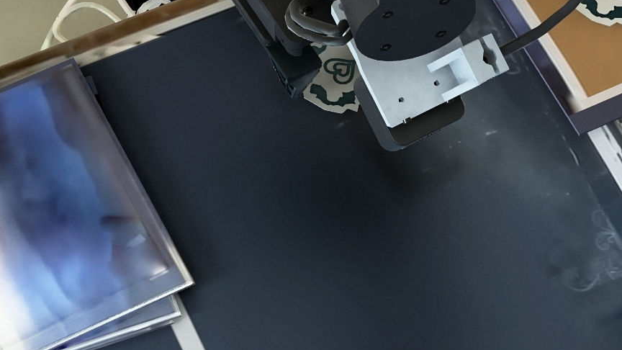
camera range to the thin rectangular panel seen at (169, 306):
41.3 in
range the thin rectangular panel seen at (169, 306) to the spot at pixel (478, 278):
6.3 in
distance from the spot at pixel (391, 248) to the spot at pixel (228, 119):
4.6 in
3D dist the spot at pixel (260, 289) to the spot at pixel (536, 14):
9.0 in
the spot at pixel (536, 14) depth (from camera):
44.9 in
